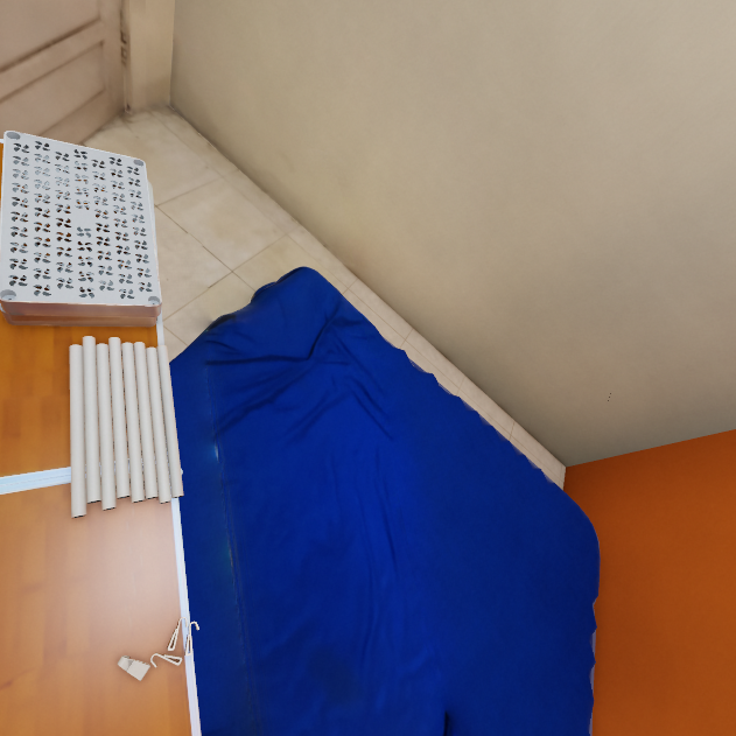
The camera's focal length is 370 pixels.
(1) Could you estimate how far point (x=467, y=563) is from the camera, in centimeters? Roughly is fine.
Solution: 123 cm
(2) The perforated tray located at (x=53, y=307) to point (x=16, y=368), how far, in centimeters? Roughly is fine.
Solution: 10 cm
(3) Along the viewing direction, how far away is the white tube located at (x=147, y=454), in centimeters? Roughly is fine.
Solution: 54 cm
(4) Depth to point (x=49, y=390), please. Give it in centimeters. Roughly is fine.
Solution: 53 cm
(5) Give me the range from the camera to point (x=43, y=30). Give it in centimeters. Roughly is fine.
Solution: 109 cm
